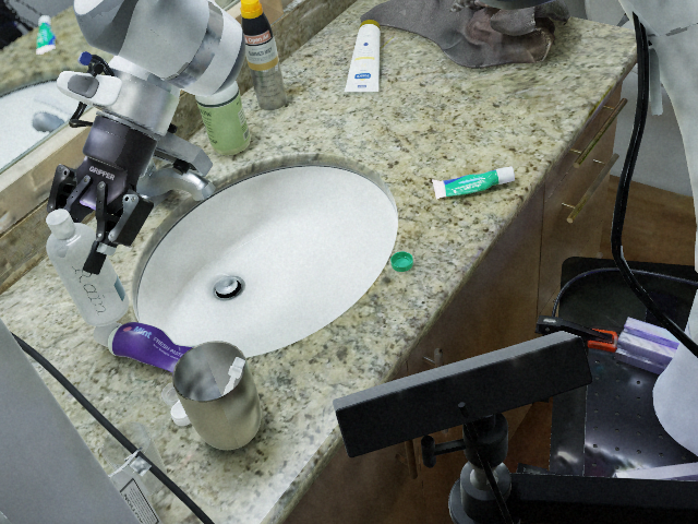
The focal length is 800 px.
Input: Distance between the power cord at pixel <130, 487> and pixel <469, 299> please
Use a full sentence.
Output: The distance from the power cord at pixel <130, 487> to pixel <469, 299> is 22.7in.
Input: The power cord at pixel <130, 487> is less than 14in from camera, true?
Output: No.
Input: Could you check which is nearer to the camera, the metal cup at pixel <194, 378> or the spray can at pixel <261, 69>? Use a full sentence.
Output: Of the metal cup at pixel <194, 378> and the spray can at pixel <261, 69>, the shallower in depth is the metal cup.
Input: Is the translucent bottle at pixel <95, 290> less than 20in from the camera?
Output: No.
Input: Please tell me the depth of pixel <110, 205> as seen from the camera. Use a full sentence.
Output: Pixel <110, 205> is at a depth of 36.0in.
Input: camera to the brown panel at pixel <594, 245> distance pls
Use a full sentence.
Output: In this image, the depth of the brown panel at pixel <594, 245> is roughly 68.4in.
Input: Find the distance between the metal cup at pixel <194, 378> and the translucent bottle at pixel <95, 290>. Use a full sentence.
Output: Measured point to point, the metal cup at pixel <194, 378> and the translucent bottle at pixel <95, 290> are 6.3in apart.
